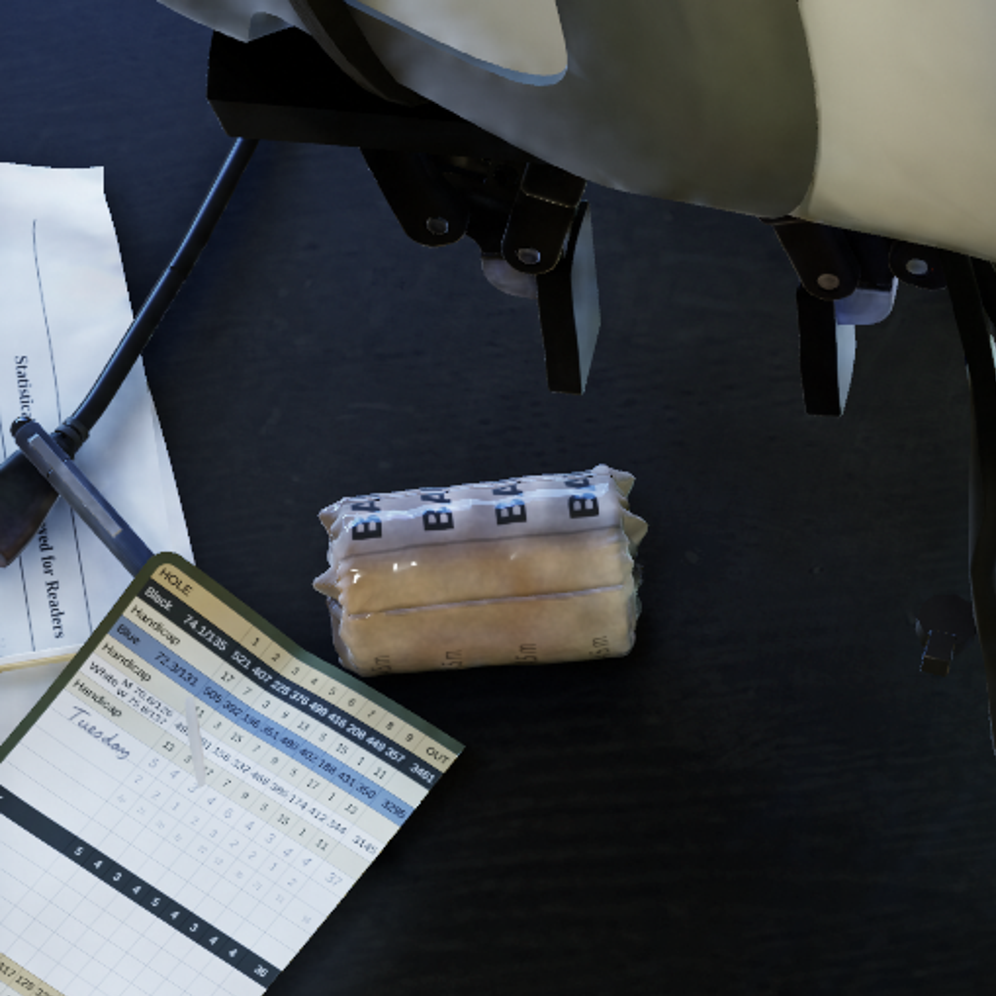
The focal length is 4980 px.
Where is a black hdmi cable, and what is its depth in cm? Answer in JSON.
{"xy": [153, 316], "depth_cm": 137.2}
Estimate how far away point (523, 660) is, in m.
1.31
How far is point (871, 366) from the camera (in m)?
1.38
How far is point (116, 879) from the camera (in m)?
1.28
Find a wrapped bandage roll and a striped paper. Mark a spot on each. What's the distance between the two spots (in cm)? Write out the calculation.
Wrapped bandage roll: at (452, 588), depth ≈ 129.2 cm
Striped paper: at (274, 844), depth ≈ 128.4 cm
Offset across the image ≈ 8.0 cm
Depth offset = 129.2 - 128.4 = 0.8 cm
Total distance = √(offset across the image² + depth offset²) = √(8.0² + 0.8²) = 8.0 cm
